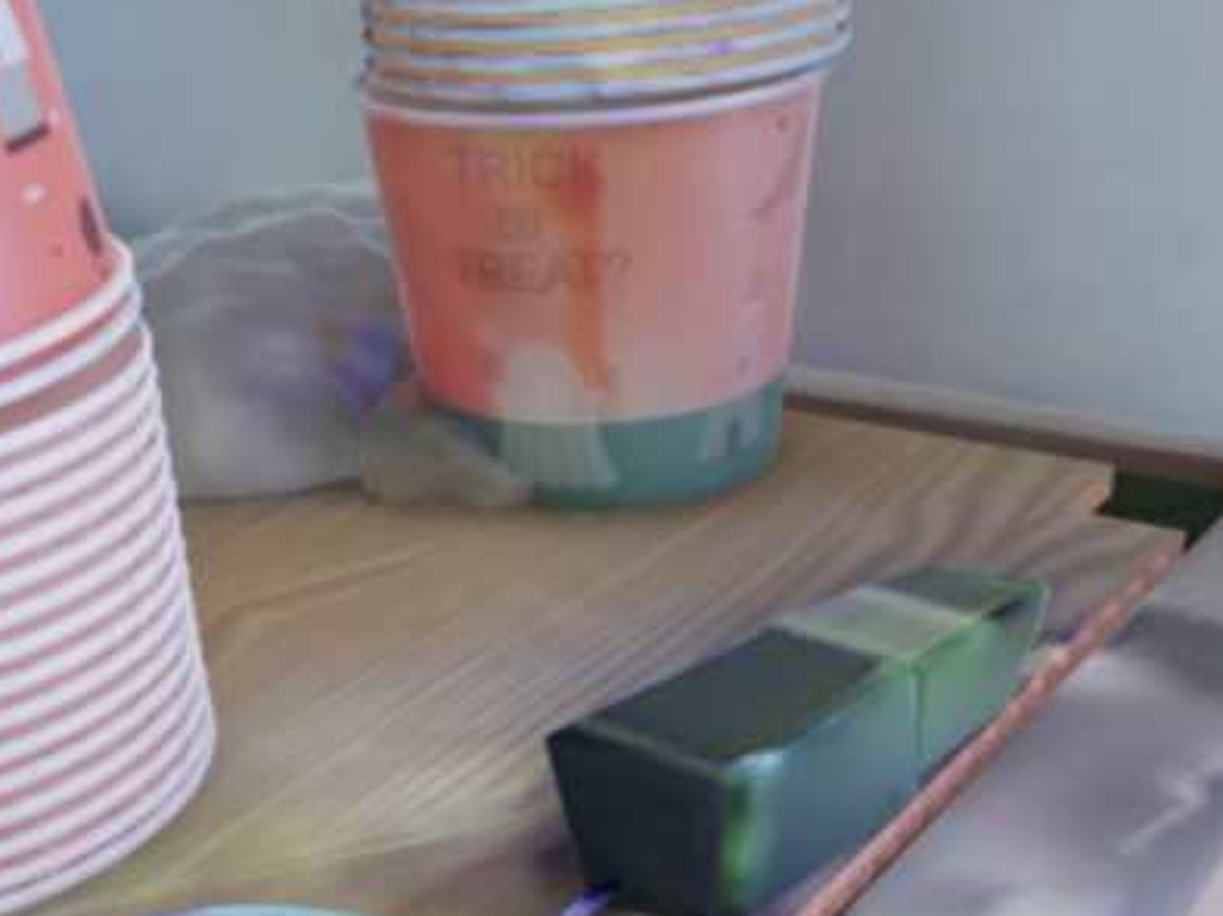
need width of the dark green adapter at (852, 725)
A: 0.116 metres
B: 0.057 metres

B

